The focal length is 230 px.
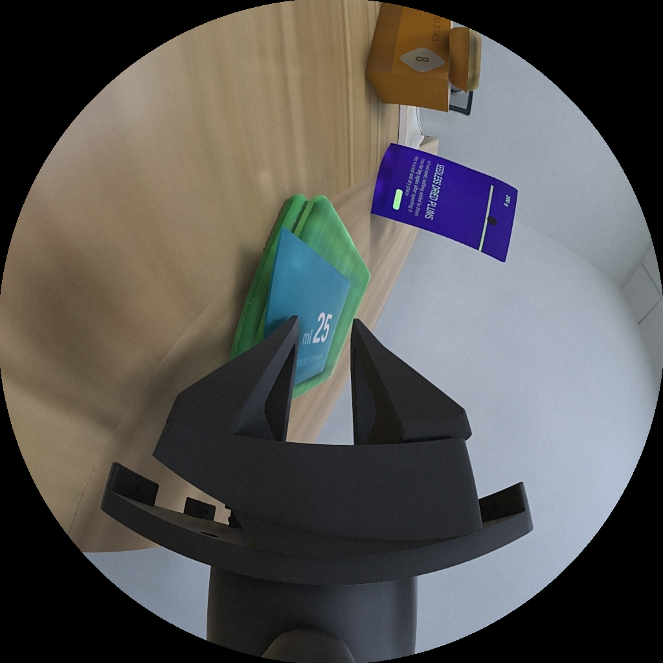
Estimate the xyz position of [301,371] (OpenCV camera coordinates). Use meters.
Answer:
(-0.021, 0.029, 0.161)

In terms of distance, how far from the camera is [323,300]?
0.153m

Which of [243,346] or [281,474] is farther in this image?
[243,346]

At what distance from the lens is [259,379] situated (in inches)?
2.24

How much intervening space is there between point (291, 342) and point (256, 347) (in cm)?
2.2

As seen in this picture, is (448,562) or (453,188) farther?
(453,188)

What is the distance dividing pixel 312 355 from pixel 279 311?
0.215ft

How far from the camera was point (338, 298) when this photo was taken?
0.585 ft

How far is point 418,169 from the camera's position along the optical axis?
0.775ft

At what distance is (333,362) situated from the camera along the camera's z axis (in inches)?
9.97

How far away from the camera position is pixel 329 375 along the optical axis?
25.7 centimetres

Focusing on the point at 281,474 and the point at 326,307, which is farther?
the point at 326,307

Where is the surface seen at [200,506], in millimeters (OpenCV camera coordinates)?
(-51, 67, 60)

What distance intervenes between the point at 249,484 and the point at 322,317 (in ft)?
0.432

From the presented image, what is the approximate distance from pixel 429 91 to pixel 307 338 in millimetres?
266

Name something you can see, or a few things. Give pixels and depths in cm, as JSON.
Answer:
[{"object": "purple package", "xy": [422, 182], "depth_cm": 24.0}]

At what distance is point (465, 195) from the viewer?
9.22 inches

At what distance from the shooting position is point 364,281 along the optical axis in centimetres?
24.3
